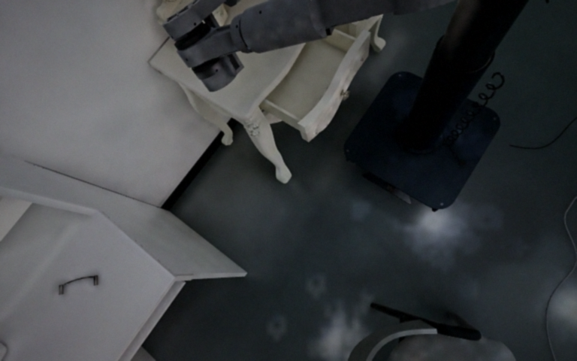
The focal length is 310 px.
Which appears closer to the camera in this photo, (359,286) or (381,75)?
(359,286)

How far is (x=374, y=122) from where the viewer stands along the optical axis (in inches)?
57.21

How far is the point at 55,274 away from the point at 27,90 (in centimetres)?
55.3

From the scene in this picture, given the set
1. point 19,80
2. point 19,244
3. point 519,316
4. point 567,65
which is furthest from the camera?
point 567,65

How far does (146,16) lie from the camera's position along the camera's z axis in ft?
3.469

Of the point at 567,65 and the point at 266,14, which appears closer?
the point at 266,14

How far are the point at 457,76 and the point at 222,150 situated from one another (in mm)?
1301

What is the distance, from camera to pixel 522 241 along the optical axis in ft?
4.680

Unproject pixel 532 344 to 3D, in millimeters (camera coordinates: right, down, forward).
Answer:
(1031, 694, 1312)

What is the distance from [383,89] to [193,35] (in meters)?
1.193

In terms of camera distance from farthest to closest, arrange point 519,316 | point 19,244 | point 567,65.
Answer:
point 567,65, point 519,316, point 19,244

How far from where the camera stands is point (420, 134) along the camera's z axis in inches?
48.76

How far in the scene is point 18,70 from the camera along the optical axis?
84.6 cm

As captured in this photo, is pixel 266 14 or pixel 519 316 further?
pixel 519 316

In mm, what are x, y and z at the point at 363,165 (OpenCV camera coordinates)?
(339, -70, 1406)

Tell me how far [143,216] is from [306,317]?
2.890 feet

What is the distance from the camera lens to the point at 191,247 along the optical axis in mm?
1352

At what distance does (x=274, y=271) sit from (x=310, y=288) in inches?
7.90

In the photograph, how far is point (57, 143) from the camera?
104.5cm

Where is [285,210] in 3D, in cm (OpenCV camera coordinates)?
(-1.4, 16.3, 166.2)

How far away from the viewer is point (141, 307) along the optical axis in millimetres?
888

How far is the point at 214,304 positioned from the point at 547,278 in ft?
5.085

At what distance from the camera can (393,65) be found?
1.790 metres
